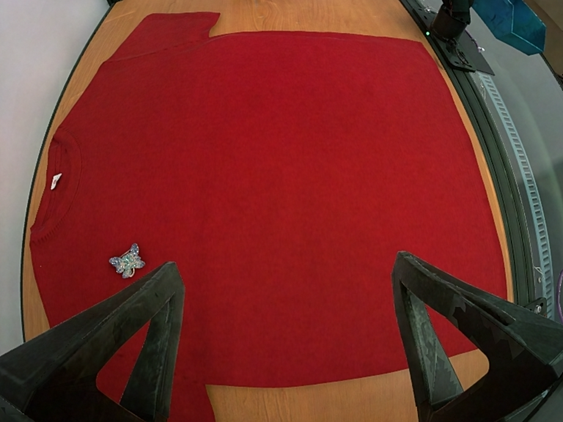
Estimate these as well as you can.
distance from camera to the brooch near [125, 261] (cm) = 24.4
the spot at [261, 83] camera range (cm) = 31.8
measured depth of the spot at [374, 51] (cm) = 34.4
